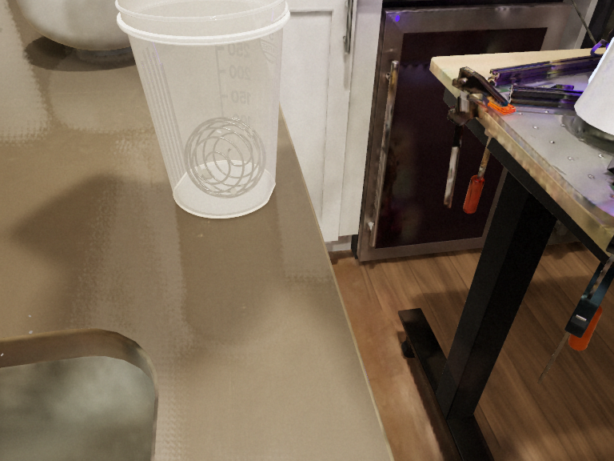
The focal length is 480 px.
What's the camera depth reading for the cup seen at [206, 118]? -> About 256 mm.
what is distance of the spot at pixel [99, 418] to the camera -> I'd say 280 mm.
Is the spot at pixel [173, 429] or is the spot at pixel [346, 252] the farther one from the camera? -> The farther one is the spot at pixel [346, 252].
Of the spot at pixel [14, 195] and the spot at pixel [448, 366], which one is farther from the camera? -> the spot at pixel [448, 366]
